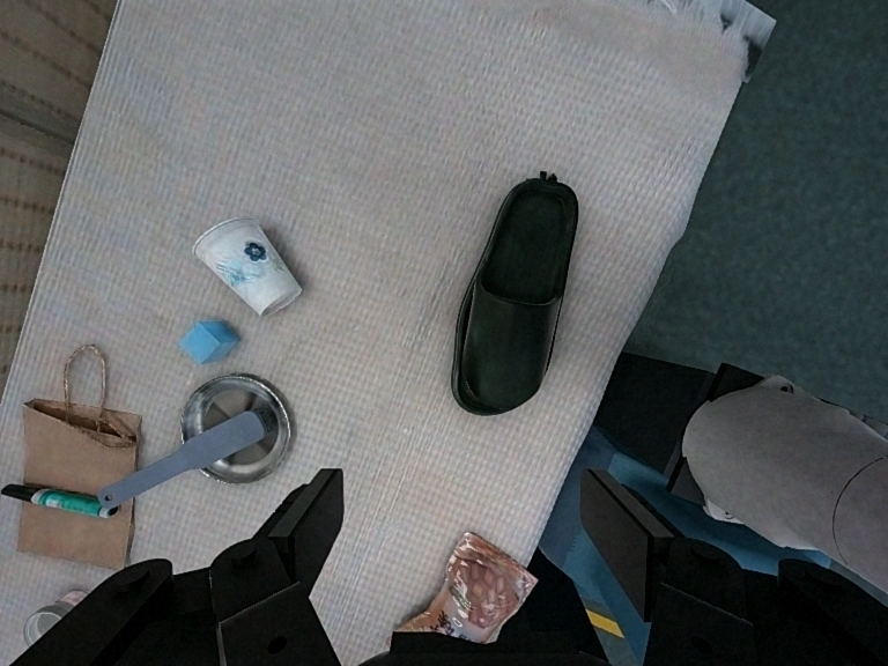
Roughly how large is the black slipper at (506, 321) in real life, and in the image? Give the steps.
True size ≈ 27.4 cm
Endpoints: (488, 416), (536, 178)
Size in pixels = √((536 − 488)² + (416 − 178)²) = 243 px
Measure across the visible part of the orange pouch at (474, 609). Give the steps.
True size ≈ 9.0 cm
Endpoints: (441, 586), (500, 627)
Size in pixels = √((500 − 441)² + (627 − 586)²) = 72 px
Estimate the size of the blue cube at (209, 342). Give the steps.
True size ≈ 4.9 cm
Endpoints: (193, 326), (224, 357)
Size in pixels = √((224 − 193)² + (357 − 326)²) = 44 px
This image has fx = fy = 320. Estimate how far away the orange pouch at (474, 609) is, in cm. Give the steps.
Depth = focal length × true size / size in pixels = 320 × 9.0 / 72 = 40.0 cm
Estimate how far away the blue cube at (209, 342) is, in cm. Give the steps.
Depth = focal length × true size / size in pixels = 320 × 4.9 / 44 = 35.6 cm
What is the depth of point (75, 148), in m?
0.39
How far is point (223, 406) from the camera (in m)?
0.40
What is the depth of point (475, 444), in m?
0.40
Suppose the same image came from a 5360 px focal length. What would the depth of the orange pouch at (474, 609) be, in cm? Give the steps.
Depth = focal length × true size / size in pixels = 5360 × 9.0 / 72 = 670.0 cm
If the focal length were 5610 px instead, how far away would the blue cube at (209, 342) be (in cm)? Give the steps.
Depth = focal length × true size / size in pixels = 5610 × 4.9 / 44 = 624.8 cm
